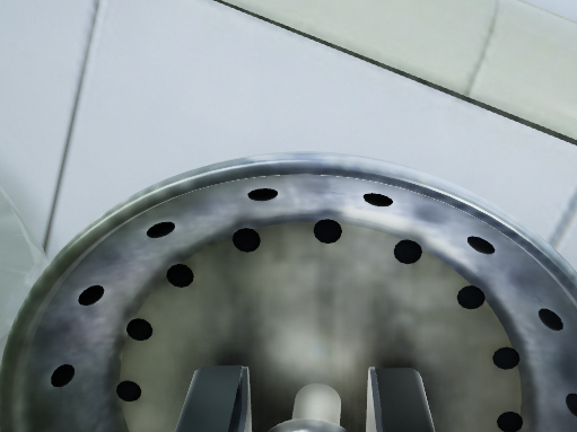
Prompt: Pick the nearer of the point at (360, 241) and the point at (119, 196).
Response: The point at (360, 241)

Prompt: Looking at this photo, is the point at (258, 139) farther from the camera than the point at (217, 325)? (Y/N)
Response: Y

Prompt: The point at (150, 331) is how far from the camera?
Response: Approximately 103 mm

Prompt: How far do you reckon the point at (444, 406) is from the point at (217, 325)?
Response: Approximately 33 mm

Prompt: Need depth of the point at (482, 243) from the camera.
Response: Approximately 86 mm

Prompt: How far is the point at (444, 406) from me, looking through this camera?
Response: Approximately 103 mm

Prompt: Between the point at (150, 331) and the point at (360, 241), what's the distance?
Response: Approximately 31 mm

